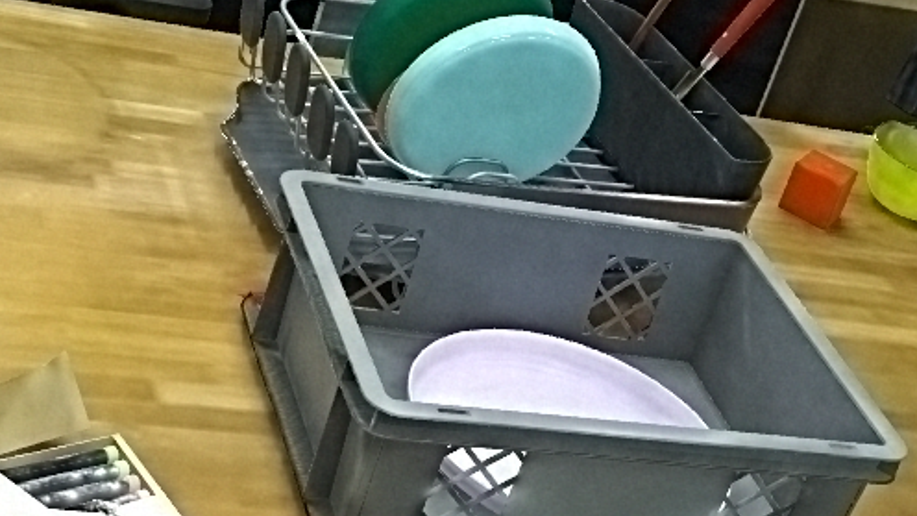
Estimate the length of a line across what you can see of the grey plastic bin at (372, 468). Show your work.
Physical size ≈ 45.9 cm
Opposite edges: (255, 353), (905, 445)
Size in the image = √((905 − 255)² + (445 − 353)²) = 656 px
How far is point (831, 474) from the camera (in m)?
1.440
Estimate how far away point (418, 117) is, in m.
1.719
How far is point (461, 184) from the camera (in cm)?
163.3
